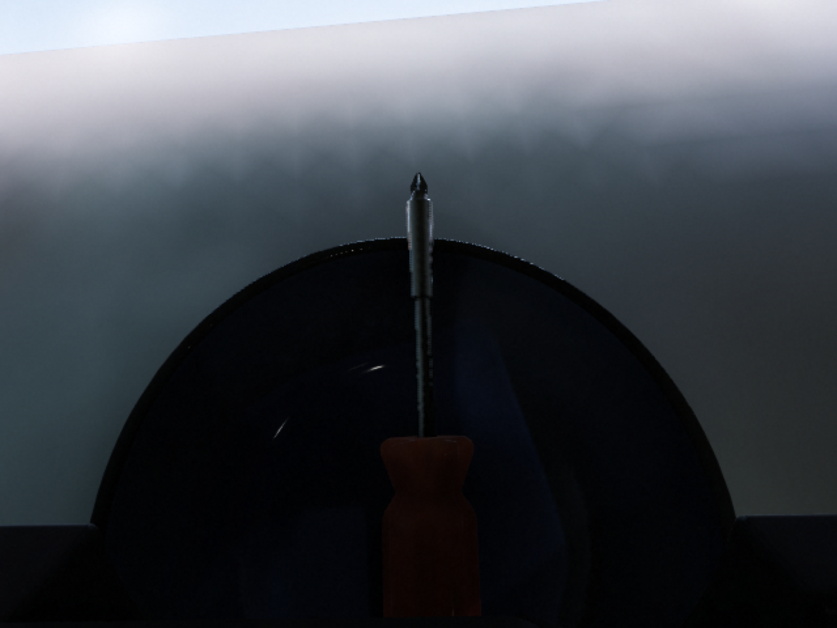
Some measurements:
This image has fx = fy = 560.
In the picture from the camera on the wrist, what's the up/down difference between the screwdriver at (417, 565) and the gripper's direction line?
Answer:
Up by 0.2 cm
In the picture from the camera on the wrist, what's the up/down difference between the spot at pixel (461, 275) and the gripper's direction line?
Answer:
Up by 7.0 cm
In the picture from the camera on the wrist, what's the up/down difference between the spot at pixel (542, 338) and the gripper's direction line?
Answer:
Up by 4.8 cm
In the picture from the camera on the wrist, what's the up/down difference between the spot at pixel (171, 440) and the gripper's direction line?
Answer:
Up by 2.5 cm
